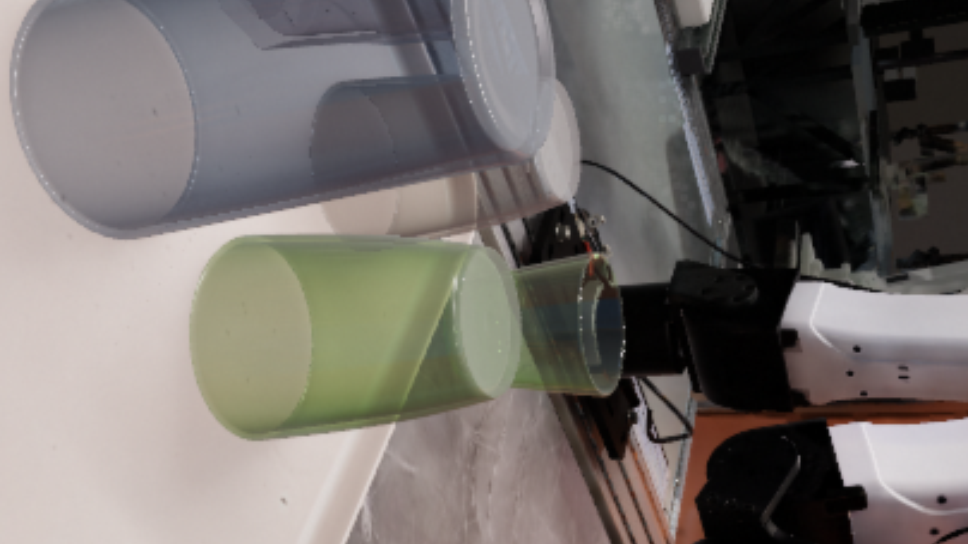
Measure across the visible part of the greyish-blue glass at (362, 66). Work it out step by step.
Real size: about 15.5 cm
Endpoints: (14, 124), (551, 35)
Size in the image = sqrt((551 - 14)^2 + (124 - 35)^2) = 544 px
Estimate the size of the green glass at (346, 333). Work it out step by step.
Real size: about 11.6 cm
Endpoints: (189, 340), (522, 326)
Size in the image = sqrt((522 - 189)^2 + (340 - 326)^2) = 333 px
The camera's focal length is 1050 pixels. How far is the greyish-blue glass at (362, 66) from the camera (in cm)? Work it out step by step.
Depth = focal length * real size / size in the image = 1050 * 15.5 / 544 = 29.9 cm
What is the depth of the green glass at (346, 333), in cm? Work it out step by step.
Depth = focal length * real size / size in the image = 1050 * 11.6 / 333 = 36.6 cm
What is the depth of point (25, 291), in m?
0.302
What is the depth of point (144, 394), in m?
0.343
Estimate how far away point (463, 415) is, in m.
0.569
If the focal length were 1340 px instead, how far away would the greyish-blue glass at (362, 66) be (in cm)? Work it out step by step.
Depth = focal length * real size / size in the image = 1340 * 15.5 / 544 = 38.2 cm
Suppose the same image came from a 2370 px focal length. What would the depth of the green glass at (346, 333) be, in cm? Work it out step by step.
Depth = focal length * real size / size in the image = 2370 * 11.6 / 333 = 82.6 cm
